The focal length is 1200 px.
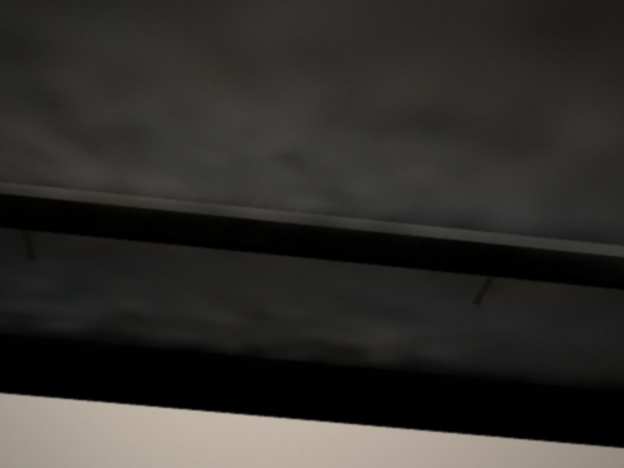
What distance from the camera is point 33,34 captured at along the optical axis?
2.346 m

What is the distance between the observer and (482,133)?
2569mm

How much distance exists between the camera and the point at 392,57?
234.7cm

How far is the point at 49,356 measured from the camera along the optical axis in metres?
3.794

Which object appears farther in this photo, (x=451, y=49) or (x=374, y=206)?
(x=374, y=206)

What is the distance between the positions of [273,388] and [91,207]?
118.2 cm

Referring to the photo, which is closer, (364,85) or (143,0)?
(143,0)

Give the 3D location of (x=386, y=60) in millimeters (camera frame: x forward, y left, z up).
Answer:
(2359, -145, 340)

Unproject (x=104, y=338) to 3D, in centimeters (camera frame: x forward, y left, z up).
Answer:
(369.4, 63.7, -32.0)

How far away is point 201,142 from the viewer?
8.736 feet

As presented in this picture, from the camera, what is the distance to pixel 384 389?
387.0 cm

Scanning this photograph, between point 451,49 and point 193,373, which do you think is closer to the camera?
point 451,49

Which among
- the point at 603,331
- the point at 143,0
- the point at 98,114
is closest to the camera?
the point at 143,0

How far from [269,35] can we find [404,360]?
1.653 metres

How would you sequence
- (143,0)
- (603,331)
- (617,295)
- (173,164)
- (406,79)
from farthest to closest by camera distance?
(603,331) → (617,295) → (173,164) → (406,79) → (143,0)

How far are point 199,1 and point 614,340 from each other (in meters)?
1.829

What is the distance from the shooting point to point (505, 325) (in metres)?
3.446

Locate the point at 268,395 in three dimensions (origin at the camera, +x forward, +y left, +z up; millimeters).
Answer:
(3816, 139, -514)

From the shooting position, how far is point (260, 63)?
2389mm

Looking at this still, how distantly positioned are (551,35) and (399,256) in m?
0.804

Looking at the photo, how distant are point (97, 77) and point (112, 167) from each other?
360 mm

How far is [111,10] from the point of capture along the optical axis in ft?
7.437

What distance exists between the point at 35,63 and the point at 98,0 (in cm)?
26.4
